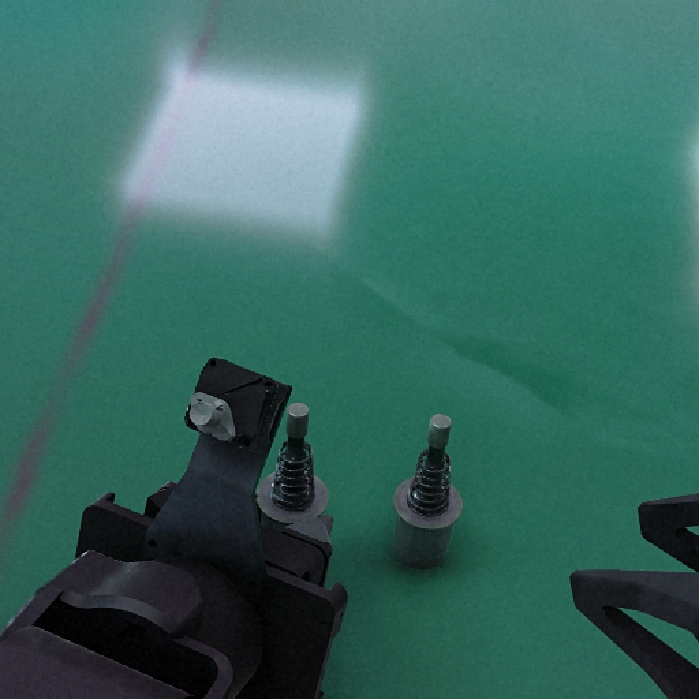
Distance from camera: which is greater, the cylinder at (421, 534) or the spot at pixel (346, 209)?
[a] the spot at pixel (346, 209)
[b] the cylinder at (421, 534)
[a] the spot at pixel (346, 209)
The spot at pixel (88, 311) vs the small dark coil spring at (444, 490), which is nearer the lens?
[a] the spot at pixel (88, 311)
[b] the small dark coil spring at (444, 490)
[b] the small dark coil spring at (444, 490)
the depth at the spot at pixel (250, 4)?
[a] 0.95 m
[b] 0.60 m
[a] 0.95 m
